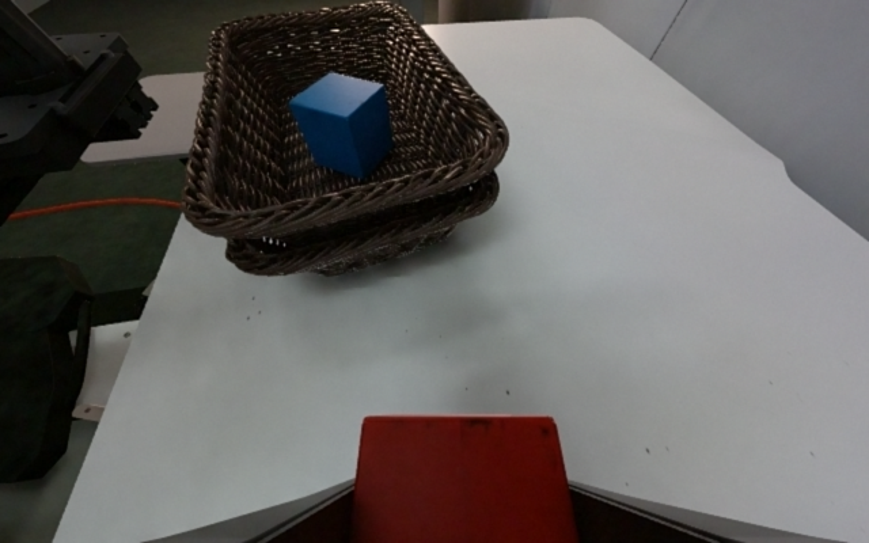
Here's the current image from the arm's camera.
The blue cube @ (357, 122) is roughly 7.1 cm across.
